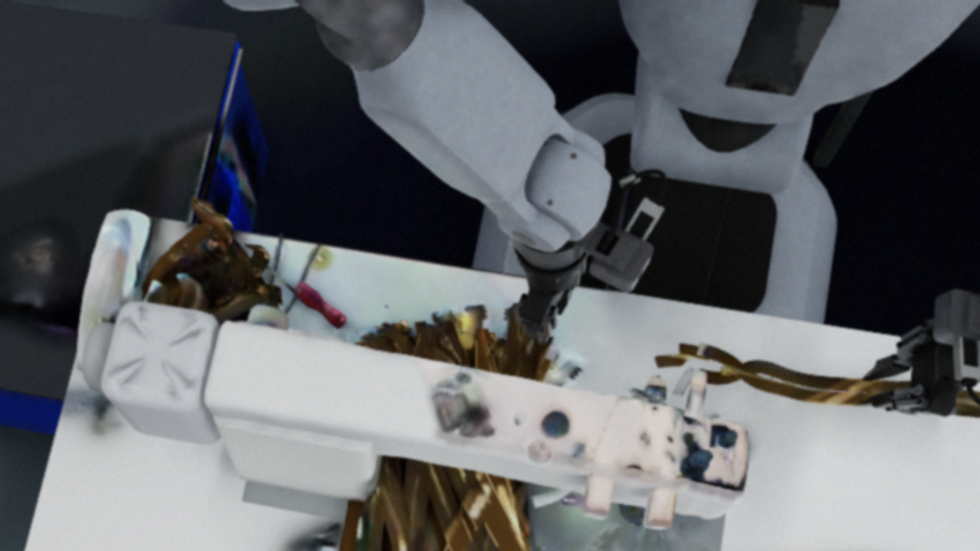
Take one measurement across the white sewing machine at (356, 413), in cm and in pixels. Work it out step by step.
Physical size ≈ 61.8 cm
Edges: (82, 361), (745, 487)
Apparent size = sqrt((745 - 82)^2 + (487 - 361)^2) = 675 px
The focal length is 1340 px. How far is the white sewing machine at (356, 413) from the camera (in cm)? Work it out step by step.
Depth = focal length * physical size / apparent size = 1340 * 61.8 / 675 = 122.7 cm
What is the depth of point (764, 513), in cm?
139.6
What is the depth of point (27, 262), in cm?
192.5
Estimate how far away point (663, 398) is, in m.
1.20
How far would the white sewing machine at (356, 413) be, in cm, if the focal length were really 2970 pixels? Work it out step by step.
Depth = focal length * physical size / apparent size = 2970 * 61.8 / 675 = 271.9 cm
